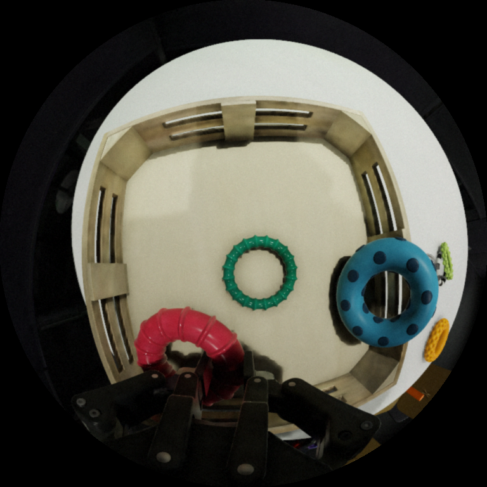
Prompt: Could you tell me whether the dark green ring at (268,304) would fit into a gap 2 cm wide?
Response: no

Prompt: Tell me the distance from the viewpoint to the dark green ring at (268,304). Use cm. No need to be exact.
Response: The dark green ring at (268,304) sits about 13 cm away.

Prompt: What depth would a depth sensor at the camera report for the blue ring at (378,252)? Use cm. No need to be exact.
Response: Maybe 9 cm.

